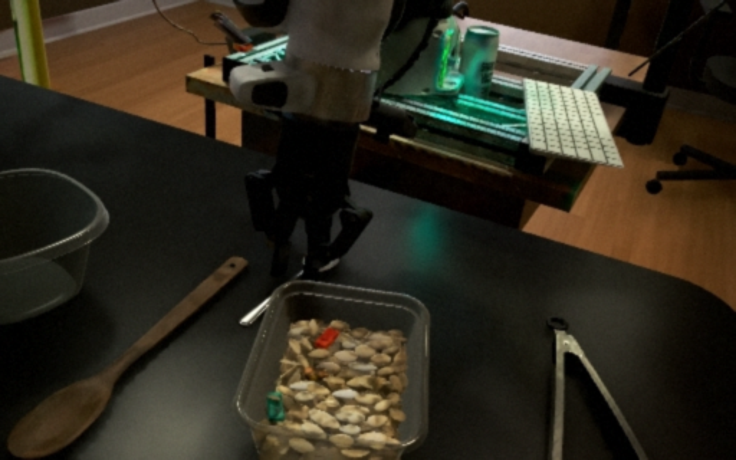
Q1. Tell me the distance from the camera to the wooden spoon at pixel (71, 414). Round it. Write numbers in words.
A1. Fifty-four centimetres

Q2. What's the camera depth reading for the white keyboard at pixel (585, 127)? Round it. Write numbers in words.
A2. Ninety-four centimetres

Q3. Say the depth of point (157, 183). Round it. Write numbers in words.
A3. Eighty-eight centimetres

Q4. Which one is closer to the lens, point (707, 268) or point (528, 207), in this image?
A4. Point (528, 207)

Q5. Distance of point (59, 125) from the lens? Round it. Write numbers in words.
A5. Ninety-nine centimetres

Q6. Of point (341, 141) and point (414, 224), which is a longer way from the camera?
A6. Point (414, 224)

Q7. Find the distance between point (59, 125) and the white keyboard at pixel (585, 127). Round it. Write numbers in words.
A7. Seventy-four centimetres

